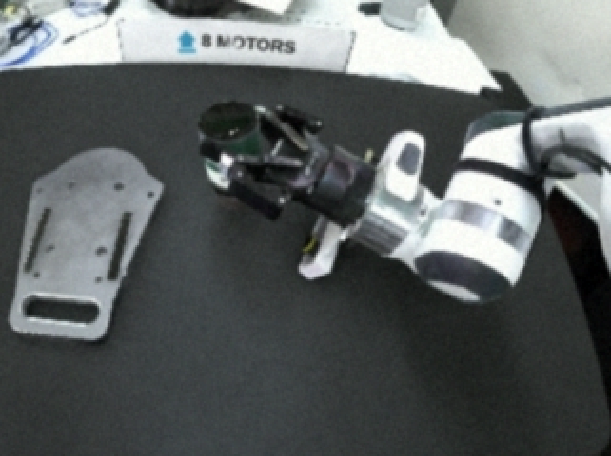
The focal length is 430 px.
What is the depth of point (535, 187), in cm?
32.0
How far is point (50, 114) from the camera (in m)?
0.64
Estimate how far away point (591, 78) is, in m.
1.13
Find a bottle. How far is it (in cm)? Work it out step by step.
Location: (236, 128)
Opposite edges: (198, 128), (258, 128)
Span in pixels = 258 - 198 = 60 px
Actual span ≈ 6.1 cm
Distance = focal length × actual span / span in pixels = 430 × 6.1 / 60 = 43.7 cm
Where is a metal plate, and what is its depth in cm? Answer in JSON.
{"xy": [73, 206], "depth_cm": 51.8}
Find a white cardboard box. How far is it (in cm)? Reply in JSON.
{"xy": [151, 37], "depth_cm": 69.8}
